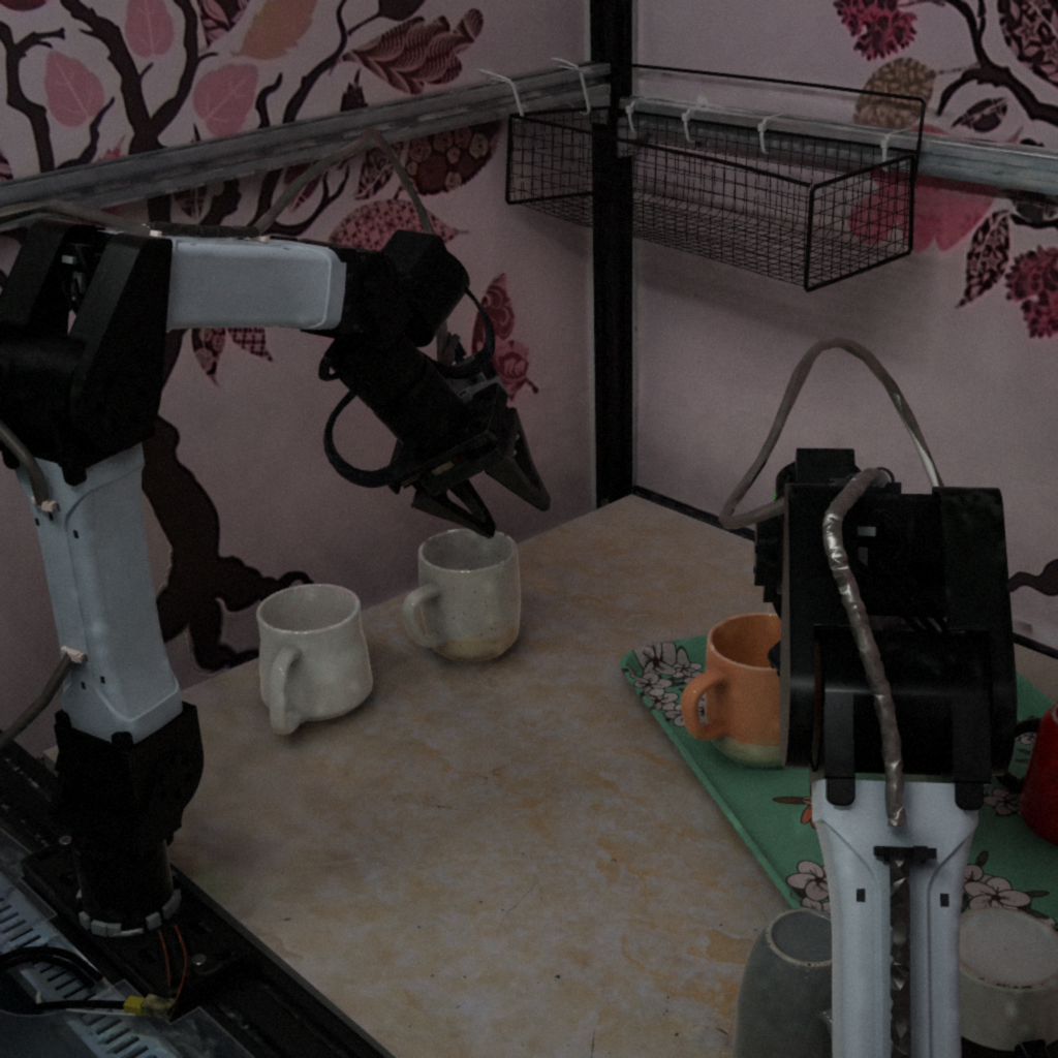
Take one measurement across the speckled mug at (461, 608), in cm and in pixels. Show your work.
Actual size ≈ 12.3 cm
Opposite edges: (461, 528), (461, 662)
Size in pixels = 662 - 528 = 134 px
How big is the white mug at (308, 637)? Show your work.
Actual size ≈ 12.1 cm
Opposite edges: (300, 584), (322, 719)
Size in pixels = √((322 - 300)² + (719 - 584)²) = 137 px
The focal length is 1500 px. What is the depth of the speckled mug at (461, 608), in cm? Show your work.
Depth = focal length × actual size / size in pixels = 1500 × 12.3 / 134 = 137.7 cm
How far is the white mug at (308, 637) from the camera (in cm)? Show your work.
Depth = focal length × actual size / size in pixels = 1500 × 12.1 / 137 = 132.5 cm
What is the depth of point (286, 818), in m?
1.132
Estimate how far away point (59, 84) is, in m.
1.141
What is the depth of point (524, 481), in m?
1.156
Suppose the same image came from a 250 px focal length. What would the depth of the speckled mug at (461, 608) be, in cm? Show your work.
Depth = focal length × actual size / size in pixels = 250 × 12.3 / 134 = 22.9 cm
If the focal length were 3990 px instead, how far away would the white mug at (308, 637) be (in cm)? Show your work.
Depth = focal length × actual size / size in pixels = 3990 × 12.1 / 137 = 352.4 cm
